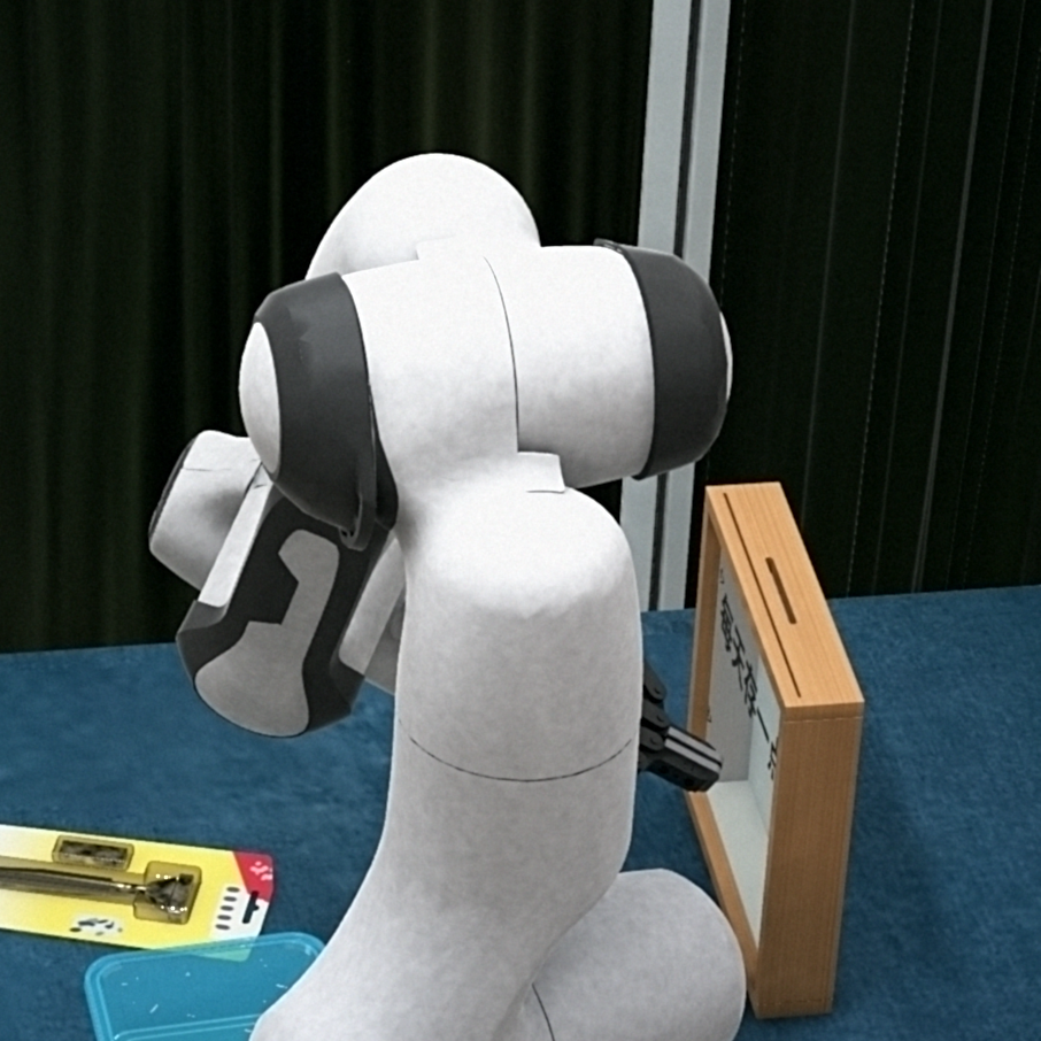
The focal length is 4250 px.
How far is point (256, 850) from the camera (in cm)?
265.7
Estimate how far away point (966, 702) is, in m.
2.808
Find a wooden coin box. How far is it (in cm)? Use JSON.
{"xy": [768, 884], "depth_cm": 248.2}
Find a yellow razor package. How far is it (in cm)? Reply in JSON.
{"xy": [145, 893], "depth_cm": 259.6}
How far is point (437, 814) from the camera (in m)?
1.881
